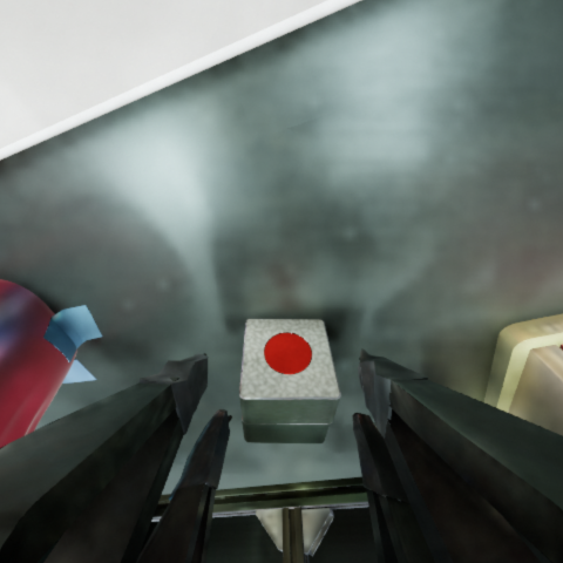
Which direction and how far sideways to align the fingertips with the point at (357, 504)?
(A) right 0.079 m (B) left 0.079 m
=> (A)
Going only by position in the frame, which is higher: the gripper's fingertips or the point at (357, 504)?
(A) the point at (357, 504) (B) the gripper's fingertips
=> (B)
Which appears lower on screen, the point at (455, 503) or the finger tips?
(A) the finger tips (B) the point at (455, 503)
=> (B)
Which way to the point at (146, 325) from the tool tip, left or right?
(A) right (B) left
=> (B)
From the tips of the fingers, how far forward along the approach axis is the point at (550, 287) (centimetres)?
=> 0.6 cm
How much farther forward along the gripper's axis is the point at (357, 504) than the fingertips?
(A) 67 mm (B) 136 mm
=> (A)
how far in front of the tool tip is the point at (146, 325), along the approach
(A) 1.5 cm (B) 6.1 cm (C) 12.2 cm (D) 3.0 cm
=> (A)
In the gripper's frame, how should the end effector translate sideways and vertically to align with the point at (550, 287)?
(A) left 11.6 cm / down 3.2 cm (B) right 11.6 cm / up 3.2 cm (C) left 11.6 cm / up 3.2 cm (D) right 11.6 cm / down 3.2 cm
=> (B)
